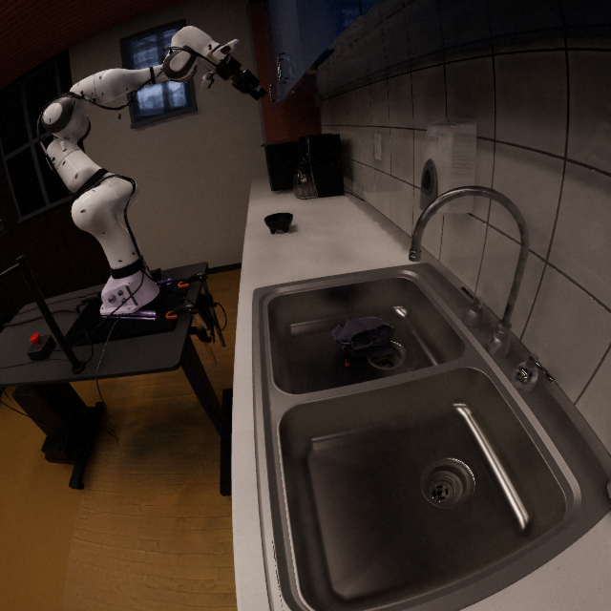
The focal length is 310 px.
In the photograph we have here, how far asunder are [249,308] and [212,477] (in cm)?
94.8

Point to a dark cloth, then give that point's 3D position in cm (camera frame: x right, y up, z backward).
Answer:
(365, 330), at (14.6, -6.2, -73.5)

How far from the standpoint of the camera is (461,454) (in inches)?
20.00

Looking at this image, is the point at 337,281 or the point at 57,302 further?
the point at 57,302

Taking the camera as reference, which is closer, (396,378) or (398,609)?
(398,609)

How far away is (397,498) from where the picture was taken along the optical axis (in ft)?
1.507

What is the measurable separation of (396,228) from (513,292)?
2.460 ft

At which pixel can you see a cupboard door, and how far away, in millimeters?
(292, 36), 639 millimeters

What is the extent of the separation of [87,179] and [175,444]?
4.268ft

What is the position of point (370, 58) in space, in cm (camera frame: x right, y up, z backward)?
(18.5, 69.7, -65.2)

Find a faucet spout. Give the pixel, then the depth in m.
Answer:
(418, 228), 0.480 m

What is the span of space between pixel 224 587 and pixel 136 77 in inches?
71.90

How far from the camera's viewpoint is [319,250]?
1052 millimetres

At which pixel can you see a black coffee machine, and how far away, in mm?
(327, 181), 1610 mm

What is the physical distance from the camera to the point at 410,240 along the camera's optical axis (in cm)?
106.6

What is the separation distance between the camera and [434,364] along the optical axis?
716 mm

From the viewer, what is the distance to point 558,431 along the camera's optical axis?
368 mm

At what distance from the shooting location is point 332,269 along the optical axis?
92.5cm

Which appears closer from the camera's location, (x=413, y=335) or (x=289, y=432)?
(x=289, y=432)

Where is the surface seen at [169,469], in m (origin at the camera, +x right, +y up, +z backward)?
(-0.672, -0.808, -1.256)

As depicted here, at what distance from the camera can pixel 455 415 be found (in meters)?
0.583
